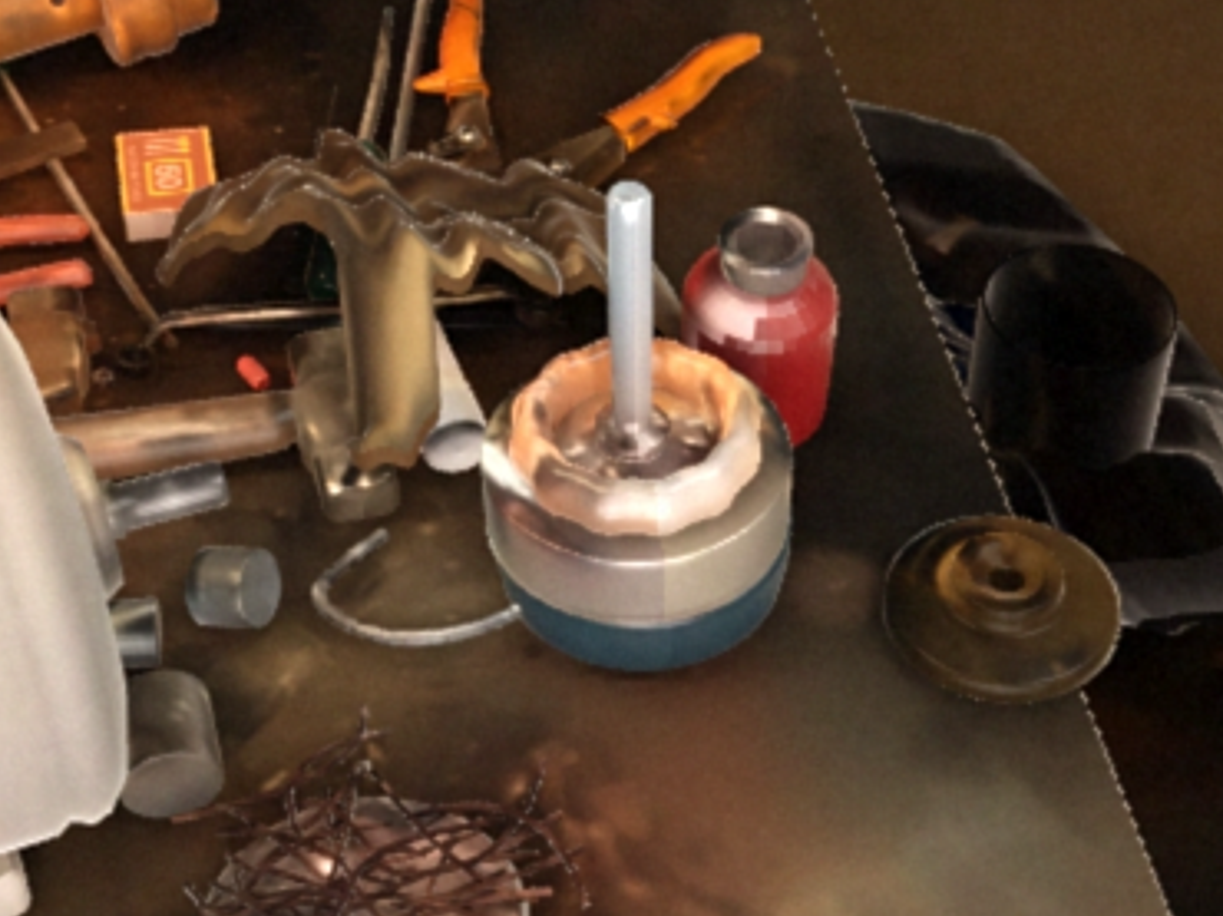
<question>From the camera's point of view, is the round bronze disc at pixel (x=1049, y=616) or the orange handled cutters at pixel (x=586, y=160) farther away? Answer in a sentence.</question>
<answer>Between the orange handled cutters at pixel (x=586, y=160) and the round bronze disc at pixel (x=1049, y=616), the greater distance from the camera belongs to the orange handled cutters.</answer>
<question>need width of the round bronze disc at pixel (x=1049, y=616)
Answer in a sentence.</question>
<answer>The true width of the round bronze disc at pixel (x=1049, y=616) is 9.2 centimeters.</answer>
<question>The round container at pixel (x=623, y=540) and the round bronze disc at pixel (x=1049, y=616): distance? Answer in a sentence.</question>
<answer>Measured in 3D, the distance from the round container at pixel (x=623, y=540) to the round bronze disc at pixel (x=1049, y=616) is 17.0 centimeters.</answer>
